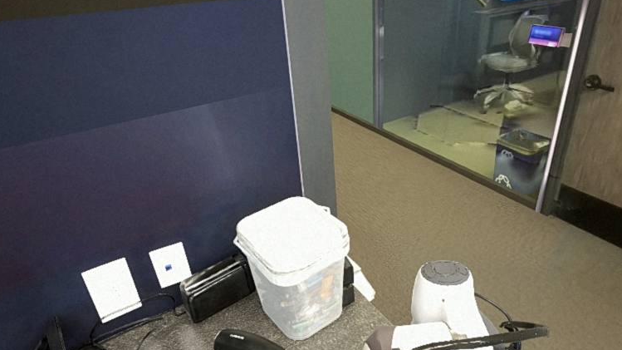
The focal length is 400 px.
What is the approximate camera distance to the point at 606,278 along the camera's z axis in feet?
6.880

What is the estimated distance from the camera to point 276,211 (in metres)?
0.981

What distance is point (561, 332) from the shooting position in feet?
6.007

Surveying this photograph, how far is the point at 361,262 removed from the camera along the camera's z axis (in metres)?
2.413

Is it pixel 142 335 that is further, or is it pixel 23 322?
pixel 142 335

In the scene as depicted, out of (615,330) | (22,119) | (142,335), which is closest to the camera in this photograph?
(22,119)

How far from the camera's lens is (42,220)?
2.734 feet

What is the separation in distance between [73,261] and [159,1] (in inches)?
21.95

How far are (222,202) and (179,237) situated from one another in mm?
126

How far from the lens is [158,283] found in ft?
3.322

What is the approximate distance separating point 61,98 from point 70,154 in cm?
10.6

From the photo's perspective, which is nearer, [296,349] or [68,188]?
[68,188]

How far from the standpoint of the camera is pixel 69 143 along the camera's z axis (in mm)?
803

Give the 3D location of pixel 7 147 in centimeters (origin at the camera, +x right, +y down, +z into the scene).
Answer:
(-52.5, -4.7, 76.0)

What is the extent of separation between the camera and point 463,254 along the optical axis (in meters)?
2.379

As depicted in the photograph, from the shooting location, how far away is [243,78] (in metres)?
0.919

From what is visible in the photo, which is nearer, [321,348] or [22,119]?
[22,119]

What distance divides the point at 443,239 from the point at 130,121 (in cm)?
213.7

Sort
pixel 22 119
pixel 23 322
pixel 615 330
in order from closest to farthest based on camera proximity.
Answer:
pixel 22 119
pixel 23 322
pixel 615 330

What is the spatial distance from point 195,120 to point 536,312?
1.933m

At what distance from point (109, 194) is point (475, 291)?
190.2 centimetres

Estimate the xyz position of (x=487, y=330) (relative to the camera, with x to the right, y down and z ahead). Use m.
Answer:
(0.228, 0.200, 0.497)

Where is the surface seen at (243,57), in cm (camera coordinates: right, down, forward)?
(-14.3, -25.4, 90.1)
